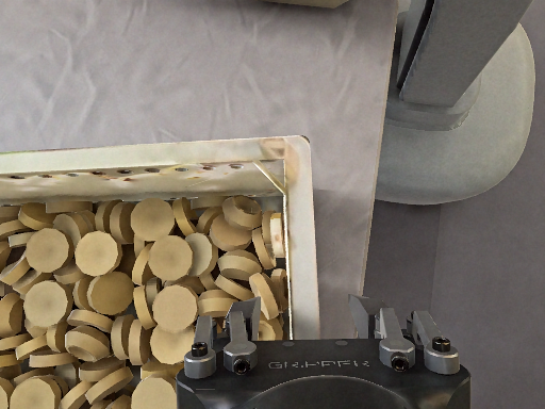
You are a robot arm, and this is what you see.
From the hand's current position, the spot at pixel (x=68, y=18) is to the left.
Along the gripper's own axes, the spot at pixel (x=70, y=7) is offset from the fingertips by 10 inches left, 11 inches up and 7 inches forward.
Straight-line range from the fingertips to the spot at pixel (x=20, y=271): 10 inches.
